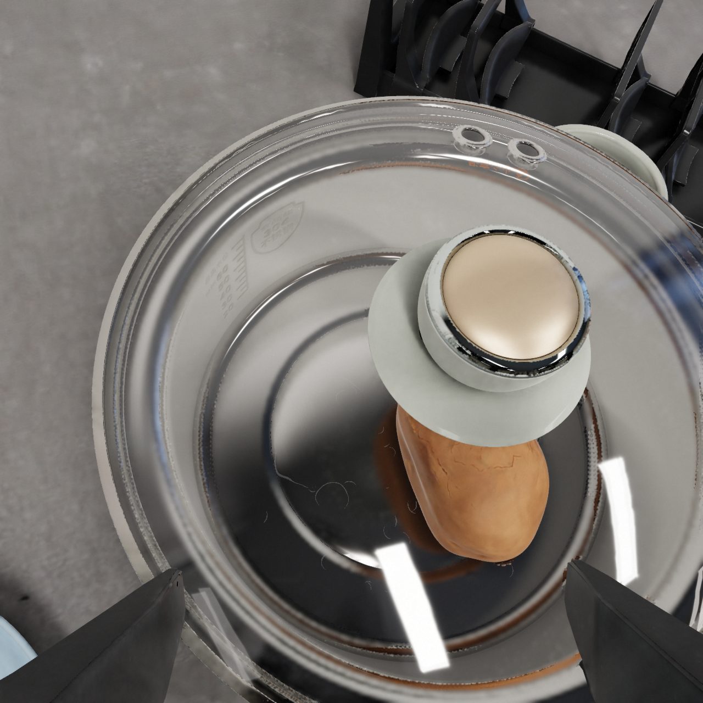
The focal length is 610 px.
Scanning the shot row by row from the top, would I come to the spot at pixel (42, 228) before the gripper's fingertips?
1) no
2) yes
2
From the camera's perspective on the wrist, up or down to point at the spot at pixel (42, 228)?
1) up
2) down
1
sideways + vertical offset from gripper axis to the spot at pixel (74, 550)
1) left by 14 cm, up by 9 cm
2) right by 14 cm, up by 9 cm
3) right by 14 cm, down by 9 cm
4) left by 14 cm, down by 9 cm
4
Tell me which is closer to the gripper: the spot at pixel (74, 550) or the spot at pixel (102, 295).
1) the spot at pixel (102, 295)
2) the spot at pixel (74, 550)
2
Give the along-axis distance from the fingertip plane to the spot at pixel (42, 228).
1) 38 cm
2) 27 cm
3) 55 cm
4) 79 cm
2
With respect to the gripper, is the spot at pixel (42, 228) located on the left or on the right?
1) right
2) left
2
